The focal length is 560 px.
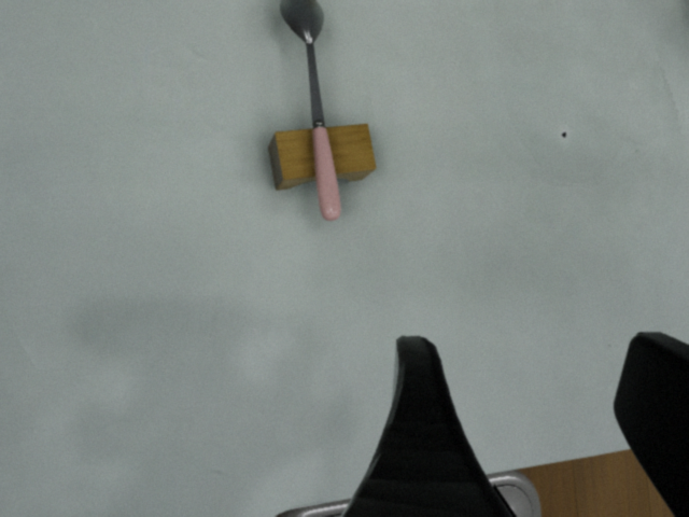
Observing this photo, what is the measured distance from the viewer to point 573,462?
127.1cm

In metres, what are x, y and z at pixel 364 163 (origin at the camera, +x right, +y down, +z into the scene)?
(0.012, -0.058, 0.342)

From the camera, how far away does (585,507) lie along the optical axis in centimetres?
126.8

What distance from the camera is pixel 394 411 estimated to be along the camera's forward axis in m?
0.083

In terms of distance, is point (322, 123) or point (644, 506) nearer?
point (322, 123)

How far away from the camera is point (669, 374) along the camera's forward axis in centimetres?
10.4

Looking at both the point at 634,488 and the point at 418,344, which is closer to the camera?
the point at 418,344

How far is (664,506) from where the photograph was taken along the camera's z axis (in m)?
1.329

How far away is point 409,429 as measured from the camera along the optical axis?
7.8 cm

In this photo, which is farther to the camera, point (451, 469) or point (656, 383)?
point (656, 383)

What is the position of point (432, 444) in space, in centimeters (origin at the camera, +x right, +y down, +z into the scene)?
(1.2, 2.4, 7.4)

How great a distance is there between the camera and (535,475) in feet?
4.071

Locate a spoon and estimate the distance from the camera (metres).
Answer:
[299,13], 0.333 metres

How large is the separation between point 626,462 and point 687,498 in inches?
55.72

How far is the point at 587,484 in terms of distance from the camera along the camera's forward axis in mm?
1276
